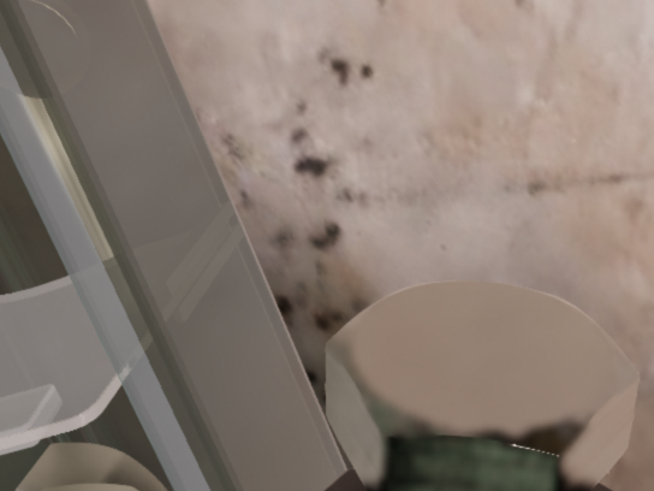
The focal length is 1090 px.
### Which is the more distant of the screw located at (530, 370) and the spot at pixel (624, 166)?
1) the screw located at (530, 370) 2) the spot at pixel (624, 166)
2) the spot at pixel (624, 166)

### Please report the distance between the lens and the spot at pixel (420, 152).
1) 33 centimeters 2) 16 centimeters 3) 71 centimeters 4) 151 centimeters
2) 16 centimeters

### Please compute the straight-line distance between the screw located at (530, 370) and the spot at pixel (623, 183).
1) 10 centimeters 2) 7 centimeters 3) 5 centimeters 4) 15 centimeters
2) 7 centimeters

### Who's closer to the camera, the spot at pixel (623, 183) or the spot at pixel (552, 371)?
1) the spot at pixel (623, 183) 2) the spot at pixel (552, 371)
2) the spot at pixel (552, 371)

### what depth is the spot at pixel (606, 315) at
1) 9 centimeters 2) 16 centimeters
2) 16 centimeters

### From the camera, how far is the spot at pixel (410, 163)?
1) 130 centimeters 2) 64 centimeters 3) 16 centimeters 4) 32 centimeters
3) 16 centimeters

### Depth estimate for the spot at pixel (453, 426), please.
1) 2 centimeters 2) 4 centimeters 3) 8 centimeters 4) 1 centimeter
3) 8 centimeters

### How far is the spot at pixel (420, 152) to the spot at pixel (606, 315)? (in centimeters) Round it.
4 centimeters

